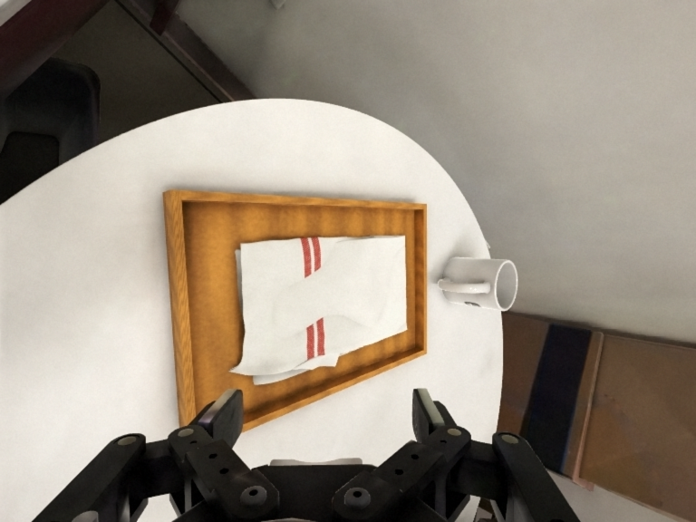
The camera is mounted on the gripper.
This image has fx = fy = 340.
### How far must the end effector move forward until its tips are level with the surface at 375,300, in inches? Round it. Say it as you would aloud.
ten inches

### Need to know: does aligning with the white mug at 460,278 require a leftward move of the jaws?
no

### Check whether the white cloth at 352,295 sits less than 20 inches away from the jaw tips.
yes

### Work out whether, in its camera frame, the gripper shifts up or down to point straight at the white mug.
up

### In which lateral direction, left or right, does the wooden tray at 215,198 sit relative to the gripper?
left

### Compute the displacement from the fingertips to the surface at 313,161 in the end-effector frame. [inches] Round it. Say it as you would aloud.
left one inch / up seven inches / forward nine inches

### how far to the surface at 180,249 from the fingertips
[inches] Round it. Say it as you would aloud.
seven inches

### Is the surface at 375,300 left or right of the gripper, and by how much, in inches? Round it. Say it as you would aloud.
right two inches

